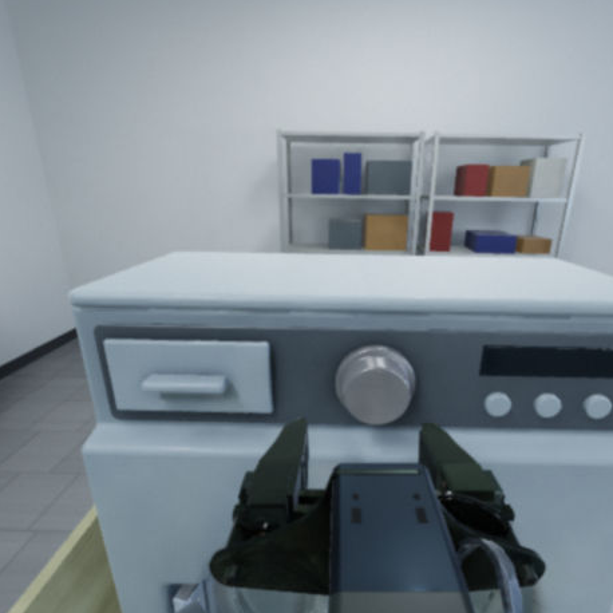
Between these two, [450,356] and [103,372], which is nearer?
[450,356]

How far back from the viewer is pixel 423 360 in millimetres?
207

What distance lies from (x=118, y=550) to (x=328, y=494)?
0.802 feet

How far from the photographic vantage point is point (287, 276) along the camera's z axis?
250 millimetres

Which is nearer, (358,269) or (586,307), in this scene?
(586,307)

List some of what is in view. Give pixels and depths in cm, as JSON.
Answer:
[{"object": "washing machine dial", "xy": [376, 382], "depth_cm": 19.3}, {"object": "washing machine soap drawer", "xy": [242, 379], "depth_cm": 21.9}]

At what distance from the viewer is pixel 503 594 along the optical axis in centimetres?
6.2

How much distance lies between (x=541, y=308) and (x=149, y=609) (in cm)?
35.5

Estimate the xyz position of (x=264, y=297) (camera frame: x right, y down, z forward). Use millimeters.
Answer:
(-24, -5, 206)

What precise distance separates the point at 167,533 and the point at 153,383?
0.388 feet

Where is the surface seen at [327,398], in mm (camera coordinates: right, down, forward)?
(15, 59, 222)

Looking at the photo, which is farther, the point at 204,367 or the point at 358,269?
the point at 358,269

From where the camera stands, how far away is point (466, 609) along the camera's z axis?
6.2 centimetres

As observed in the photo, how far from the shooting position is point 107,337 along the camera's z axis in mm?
225

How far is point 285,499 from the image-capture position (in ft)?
0.394

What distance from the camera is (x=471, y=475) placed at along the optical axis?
120mm

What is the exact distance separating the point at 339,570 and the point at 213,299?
0.161 metres

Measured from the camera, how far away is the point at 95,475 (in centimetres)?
24.2
